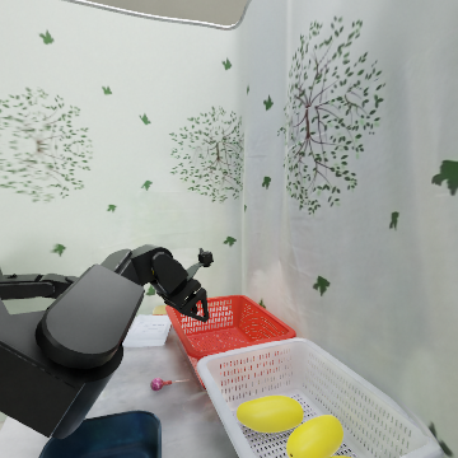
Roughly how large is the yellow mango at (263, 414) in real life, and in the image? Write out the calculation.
Physical size ≈ 12.0 cm
Endpoints: (236, 414), (303, 414)
Apparent size = 303 − 236 = 67 px
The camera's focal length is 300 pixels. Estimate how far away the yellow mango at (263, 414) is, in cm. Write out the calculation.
Distance from the camera = focal length × physical size ÷ apparent size = 300 × 12.0 ÷ 67 = 53.7 cm
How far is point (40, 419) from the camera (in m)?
0.28
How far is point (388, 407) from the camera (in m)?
0.47
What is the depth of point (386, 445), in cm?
46.1
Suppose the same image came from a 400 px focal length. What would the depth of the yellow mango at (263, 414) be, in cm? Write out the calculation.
Distance from the camera = focal length × physical size ÷ apparent size = 400 × 12.0 ÷ 67 = 71.6 cm
